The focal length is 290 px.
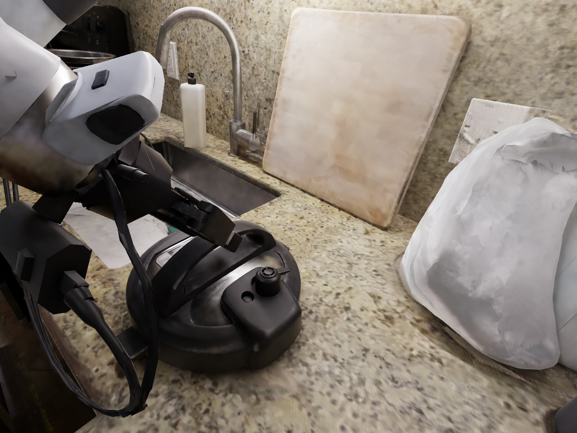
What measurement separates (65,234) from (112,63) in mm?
122

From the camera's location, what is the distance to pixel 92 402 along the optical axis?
0.733 ft

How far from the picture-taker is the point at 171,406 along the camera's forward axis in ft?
0.924

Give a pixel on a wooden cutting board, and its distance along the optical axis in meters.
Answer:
(333, 116), 0.623 meters

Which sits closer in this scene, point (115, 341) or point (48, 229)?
point (115, 341)

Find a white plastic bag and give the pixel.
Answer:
(489, 237)

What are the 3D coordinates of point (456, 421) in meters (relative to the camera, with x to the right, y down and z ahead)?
(0.174, 0.212, 0.299)

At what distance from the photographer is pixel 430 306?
38.7 cm

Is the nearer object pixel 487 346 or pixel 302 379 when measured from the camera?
pixel 302 379

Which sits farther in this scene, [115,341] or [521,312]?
[521,312]

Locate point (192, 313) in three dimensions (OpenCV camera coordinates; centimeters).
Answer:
(-10.5, 10.7, 31.7)

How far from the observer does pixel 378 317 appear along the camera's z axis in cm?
40.4

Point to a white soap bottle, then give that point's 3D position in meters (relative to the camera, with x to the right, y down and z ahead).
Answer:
(191, 113), at (-0.279, -0.297, 0.828)

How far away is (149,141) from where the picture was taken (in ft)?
2.946

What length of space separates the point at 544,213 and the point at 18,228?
1.641 feet

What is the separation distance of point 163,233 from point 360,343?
59.2 centimetres

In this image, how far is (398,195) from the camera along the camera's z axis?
0.563 m

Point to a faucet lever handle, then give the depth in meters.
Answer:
(247, 137), 0.784 meters

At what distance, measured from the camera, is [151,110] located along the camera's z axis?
0.183 m

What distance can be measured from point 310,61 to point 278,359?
591 mm

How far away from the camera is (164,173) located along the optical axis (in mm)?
250
